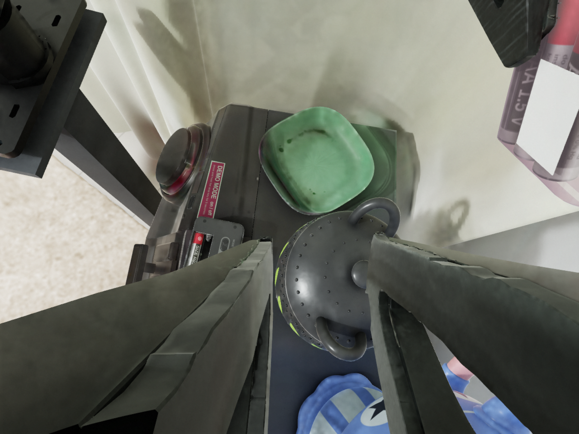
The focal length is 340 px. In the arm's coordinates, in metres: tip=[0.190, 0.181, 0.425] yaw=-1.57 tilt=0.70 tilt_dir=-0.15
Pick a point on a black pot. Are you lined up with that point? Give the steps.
Black pot: pixel (288, 311)
Where the gripper would land if it went straight down: (258, 294)
Error right in the image ≈ 0.022 m
Error up in the image ≈ -0.017 m
Image right, in the arm's axes = (cos(yaw), sin(yaw)) = (cos(-1.57), sin(-1.57)) = (0.001, -1.000)
Image up, in the arm's axes = (-sin(yaw), cos(yaw)) = (1.000, 0.001)
Move = error right · image right + error up · image up = 0.022 · (0.001, -1.000) + (-0.017) · (1.000, 0.001) = (-0.017, -0.022) m
New position = tip + move = (0.190, 0.181) + (-0.017, -0.022) = (0.173, 0.159) m
Length of the move = √((-0.017)² + (-0.022)²) = 0.028 m
Lined up (within 0.02 m)? 0.028 ≥ 0.02, so no
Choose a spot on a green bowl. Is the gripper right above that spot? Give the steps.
Green bowl: pixel (308, 167)
Where the gripper would land if it went straight down: (258, 294)
Error right in the image ≈ 0.062 m
Error up in the image ≈ 0.165 m
Image right, in the arm's axes = (cos(yaw), sin(yaw)) = (cos(-1.57), sin(-1.57)) = (0.001, -1.000)
Image up, in the arm's axes = (-sin(yaw), cos(yaw)) = (1.000, 0.001)
Move = error right · image right + error up · image up = 0.062 · (0.001, -1.000) + 0.165 · (1.000, 0.001) = (0.165, -0.062) m
New position = tip + move = (0.190, 0.181) + (0.165, -0.062) = (0.355, 0.119) m
Length of the move = √(0.165² + (-0.062)²) = 0.176 m
Lined up (within 0.02 m)? 0.176 ≥ 0.02, so no
